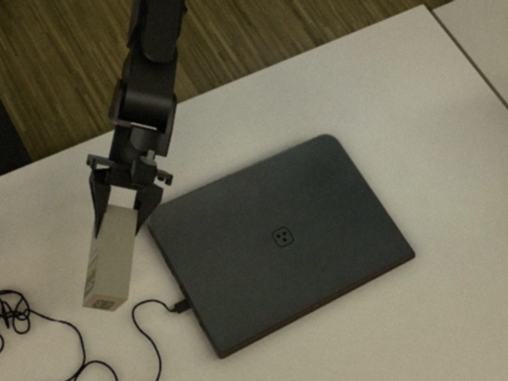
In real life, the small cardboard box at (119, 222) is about 0.131 metres long.
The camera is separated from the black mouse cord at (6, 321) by 0.934 metres.
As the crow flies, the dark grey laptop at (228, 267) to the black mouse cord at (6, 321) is 0.321 metres.
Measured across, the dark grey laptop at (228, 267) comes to 0.245 metres.
